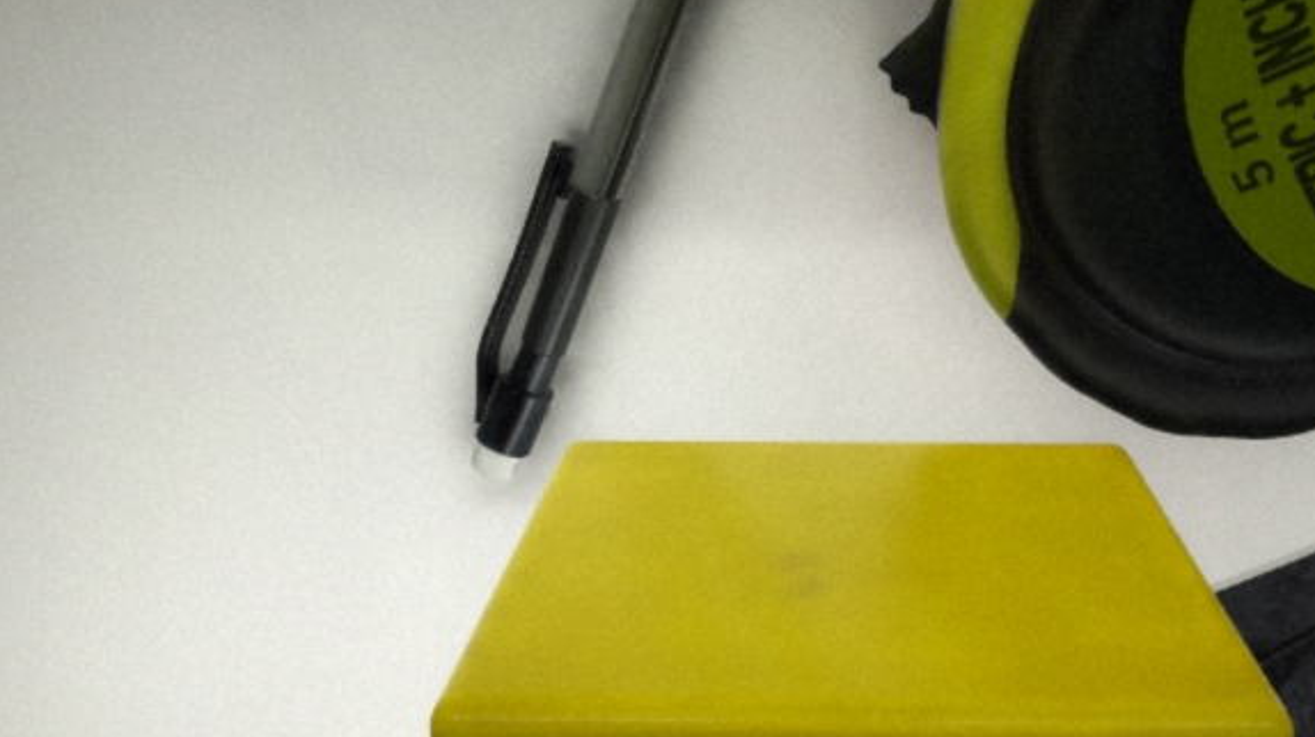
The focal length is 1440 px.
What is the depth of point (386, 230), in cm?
20.0
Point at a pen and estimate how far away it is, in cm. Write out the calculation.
Position in the image: (523, 399)
Opposite edges: (533, 192), (615, 221)
Size in the image = sqrt((615 - 533)^2 + (221 - 192)^2) = 87 px
Actual size ≈ 1.2 cm
Depth = focal length * actual size / size in the image = 1440 * 1.2 / 87 = 19.9 cm
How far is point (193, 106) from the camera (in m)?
0.194
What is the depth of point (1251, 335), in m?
0.147
